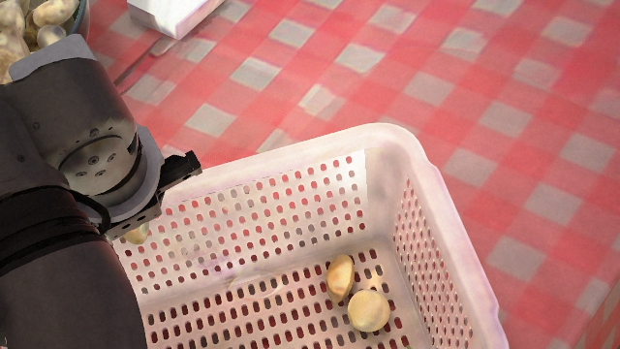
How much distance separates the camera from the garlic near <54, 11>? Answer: around 90.6 centimetres
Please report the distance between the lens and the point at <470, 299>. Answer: around 67.8 centimetres
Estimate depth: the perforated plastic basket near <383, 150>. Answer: around 78.0 centimetres
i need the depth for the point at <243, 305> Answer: around 80.5 centimetres
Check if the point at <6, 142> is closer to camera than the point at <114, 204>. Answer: yep
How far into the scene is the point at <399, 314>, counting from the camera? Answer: around 78.0 centimetres
